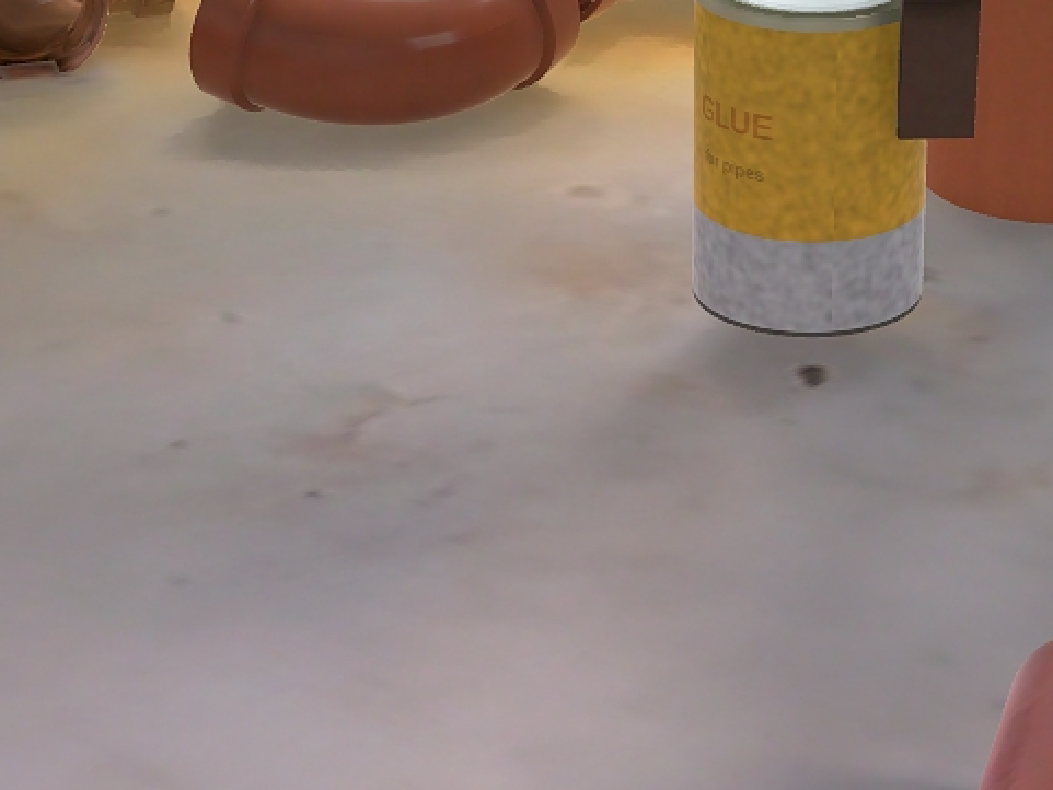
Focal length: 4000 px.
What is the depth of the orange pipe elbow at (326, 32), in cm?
167.2
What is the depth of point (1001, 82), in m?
1.55
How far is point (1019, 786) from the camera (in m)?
1.09
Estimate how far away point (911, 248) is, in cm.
143.2
